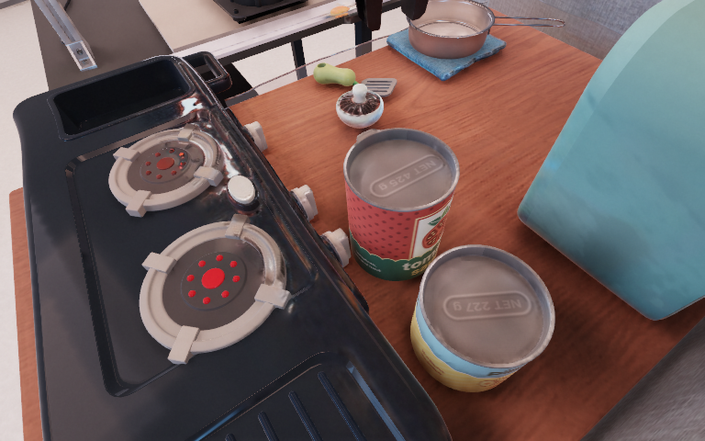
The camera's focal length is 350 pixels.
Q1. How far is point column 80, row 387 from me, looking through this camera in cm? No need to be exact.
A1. ~17 centimeters

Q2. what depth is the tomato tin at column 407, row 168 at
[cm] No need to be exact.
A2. ~21 centimeters

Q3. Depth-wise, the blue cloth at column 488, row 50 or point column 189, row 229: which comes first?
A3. point column 189, row 229

